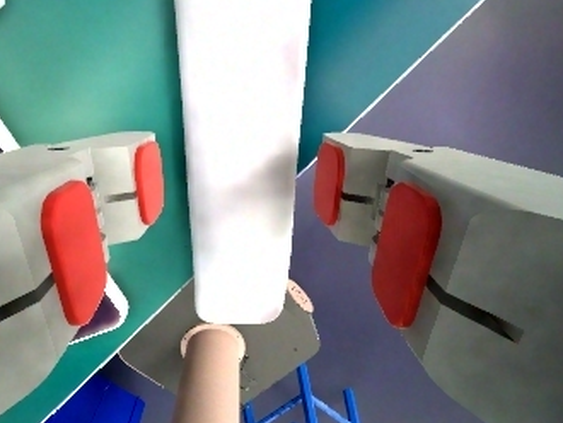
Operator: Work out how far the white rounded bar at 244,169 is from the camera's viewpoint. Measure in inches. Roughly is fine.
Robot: 6 inches
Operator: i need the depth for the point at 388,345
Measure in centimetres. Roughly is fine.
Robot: 128 centimetres
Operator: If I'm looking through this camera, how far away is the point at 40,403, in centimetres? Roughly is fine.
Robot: 20 centimetres
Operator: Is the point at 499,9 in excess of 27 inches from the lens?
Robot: yes
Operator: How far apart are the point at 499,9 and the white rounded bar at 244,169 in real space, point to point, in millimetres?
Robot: 1048 millimetres
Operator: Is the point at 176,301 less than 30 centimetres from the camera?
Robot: no
